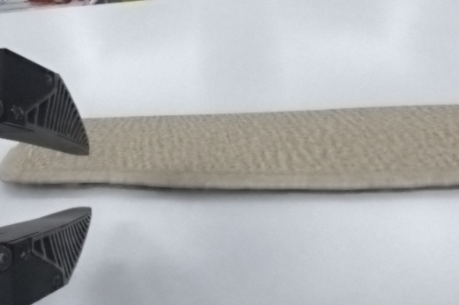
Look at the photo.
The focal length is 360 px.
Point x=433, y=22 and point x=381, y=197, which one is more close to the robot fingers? point x=381, y=197
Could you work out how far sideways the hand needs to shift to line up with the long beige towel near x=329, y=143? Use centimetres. 14.5 right
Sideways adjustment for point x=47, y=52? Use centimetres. 14.3 left
